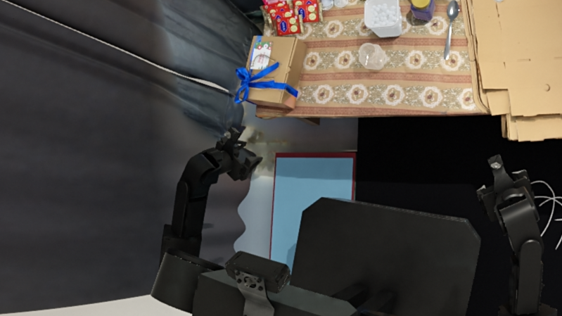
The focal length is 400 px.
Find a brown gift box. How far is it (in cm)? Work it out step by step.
Location: (269, 74)
Endpoints: (266, 105), (273, 36)
Size in the image = sqrt((273 - 266)**2 + (105 - 36)**2) = 69 px
True size ~ 23.1 cm
Depth = focal length * true size / size in the image = 400 * 23.1 / 69 = 133.9 cm
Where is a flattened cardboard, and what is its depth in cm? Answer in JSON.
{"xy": [519, 39], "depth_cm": 103.2}
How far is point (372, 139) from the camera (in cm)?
157.0
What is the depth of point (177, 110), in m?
1.443
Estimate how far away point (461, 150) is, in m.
1.410
